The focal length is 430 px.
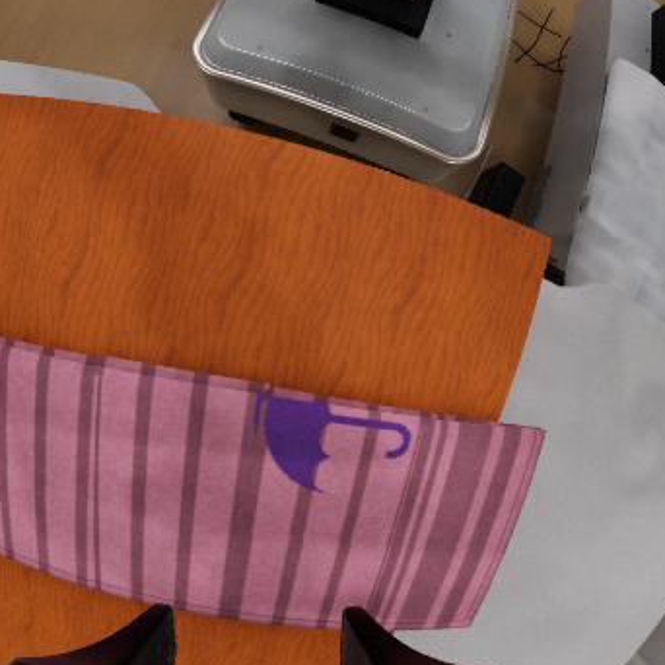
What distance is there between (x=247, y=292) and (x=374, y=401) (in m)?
0.080

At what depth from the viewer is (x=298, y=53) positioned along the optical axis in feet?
1.894

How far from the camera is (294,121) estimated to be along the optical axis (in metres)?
0.707

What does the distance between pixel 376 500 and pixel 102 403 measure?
0.471 feet

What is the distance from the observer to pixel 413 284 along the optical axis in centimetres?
20.5

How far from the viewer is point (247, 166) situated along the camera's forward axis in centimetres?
18.9

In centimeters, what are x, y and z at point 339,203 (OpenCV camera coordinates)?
(0.4, -6.0, 19.6)

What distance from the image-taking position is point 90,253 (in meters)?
0.185

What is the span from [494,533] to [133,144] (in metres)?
0.282

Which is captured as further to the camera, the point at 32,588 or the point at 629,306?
the point at 629,306

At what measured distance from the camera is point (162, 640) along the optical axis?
0.102 m

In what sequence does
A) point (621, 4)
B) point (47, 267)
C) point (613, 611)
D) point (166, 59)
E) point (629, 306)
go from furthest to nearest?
point (166, 59) → point (621, 4) → point (613, 611) → point (629, 306) → point (47, 267)

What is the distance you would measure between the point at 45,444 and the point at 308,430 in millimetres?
137

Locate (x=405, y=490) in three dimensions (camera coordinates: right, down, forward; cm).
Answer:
(3.8, 8.0, 20.9)

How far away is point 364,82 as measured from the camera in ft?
1.952

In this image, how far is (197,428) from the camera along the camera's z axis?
0.192 metres

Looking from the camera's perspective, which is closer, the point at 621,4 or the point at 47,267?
the point at 47,267
